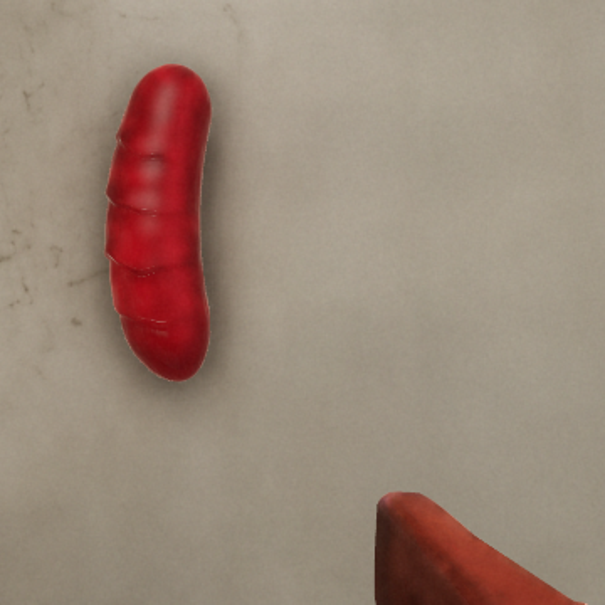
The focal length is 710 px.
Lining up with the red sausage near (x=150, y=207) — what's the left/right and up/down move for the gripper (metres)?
left by 0.009 and up by 0.048
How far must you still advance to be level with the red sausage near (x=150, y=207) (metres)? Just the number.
0.092
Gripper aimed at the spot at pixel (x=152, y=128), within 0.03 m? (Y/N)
N
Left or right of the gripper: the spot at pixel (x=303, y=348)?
right
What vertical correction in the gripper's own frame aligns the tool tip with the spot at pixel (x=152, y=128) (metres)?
up by 0.069
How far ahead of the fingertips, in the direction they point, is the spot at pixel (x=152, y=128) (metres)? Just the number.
0.102
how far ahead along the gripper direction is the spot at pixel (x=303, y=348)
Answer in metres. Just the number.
0.108
